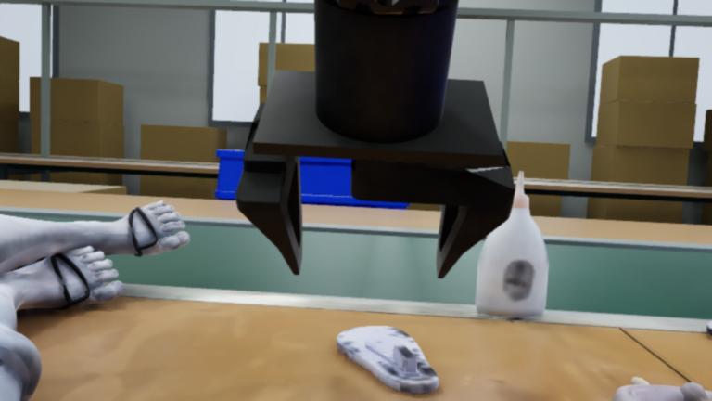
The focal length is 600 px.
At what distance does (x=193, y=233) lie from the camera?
2.755 ft

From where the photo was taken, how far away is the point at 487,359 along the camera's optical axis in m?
0.36

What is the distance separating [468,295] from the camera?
1.766 ft

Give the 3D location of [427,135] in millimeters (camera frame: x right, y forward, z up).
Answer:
(30, 254, 28)

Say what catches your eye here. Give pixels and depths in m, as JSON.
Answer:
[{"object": "white glue bottle", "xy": [517, 273], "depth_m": 0.441}, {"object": "sandal sole", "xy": [370, 343], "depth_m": 0.350}, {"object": "toy leg", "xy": [156, 218], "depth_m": 0.474}]

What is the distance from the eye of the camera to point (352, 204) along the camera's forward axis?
2.08 metres

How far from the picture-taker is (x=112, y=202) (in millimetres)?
1168

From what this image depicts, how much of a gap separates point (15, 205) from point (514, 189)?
1026 mm

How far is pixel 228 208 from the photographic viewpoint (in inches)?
45.87

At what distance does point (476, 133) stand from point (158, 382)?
19.6 centimetres

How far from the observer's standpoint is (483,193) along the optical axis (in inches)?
10.20

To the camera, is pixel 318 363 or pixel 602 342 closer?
pixel 318 363

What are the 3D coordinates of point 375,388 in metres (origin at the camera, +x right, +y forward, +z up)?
(0.010, 0.305, -0.095)

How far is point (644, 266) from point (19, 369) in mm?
693

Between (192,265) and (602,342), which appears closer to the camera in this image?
(602,342)

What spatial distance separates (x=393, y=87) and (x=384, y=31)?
0.02 metres

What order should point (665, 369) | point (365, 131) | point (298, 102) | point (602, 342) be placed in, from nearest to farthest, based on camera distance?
point (365, 131) < point (298, 102) < point (665, 369) < point (602, 342)

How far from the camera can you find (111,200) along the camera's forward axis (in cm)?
122.3
